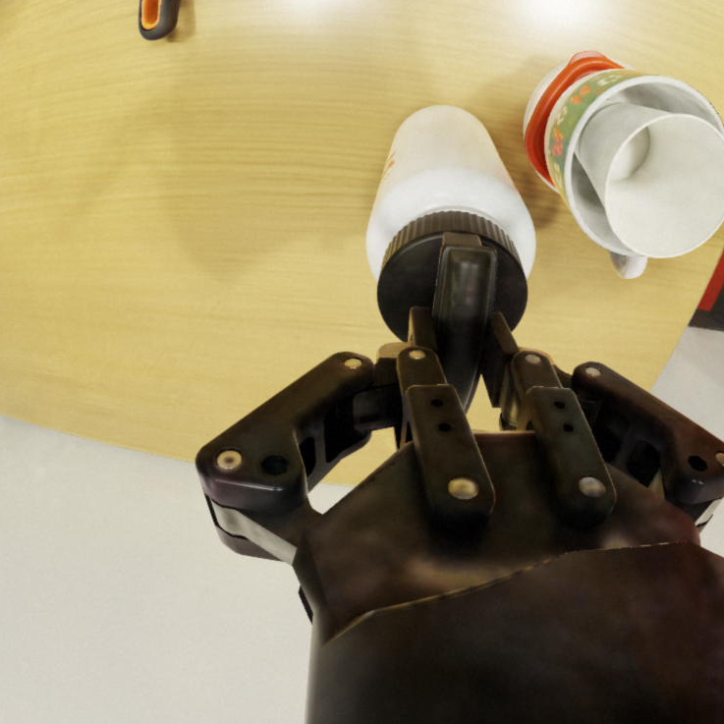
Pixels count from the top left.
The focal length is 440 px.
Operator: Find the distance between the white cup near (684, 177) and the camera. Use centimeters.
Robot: It's roughly 21.6 centimeters from the lens.
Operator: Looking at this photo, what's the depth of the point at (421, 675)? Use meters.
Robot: Around 0.036 meters.
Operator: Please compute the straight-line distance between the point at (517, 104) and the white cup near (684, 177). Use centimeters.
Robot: Straight line: 17.3 centimeters.
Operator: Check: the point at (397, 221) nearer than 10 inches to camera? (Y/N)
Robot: Y
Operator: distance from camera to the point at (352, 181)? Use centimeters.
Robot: Depth: 40.0 centimeters.
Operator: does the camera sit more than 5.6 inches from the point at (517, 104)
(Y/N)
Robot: Y
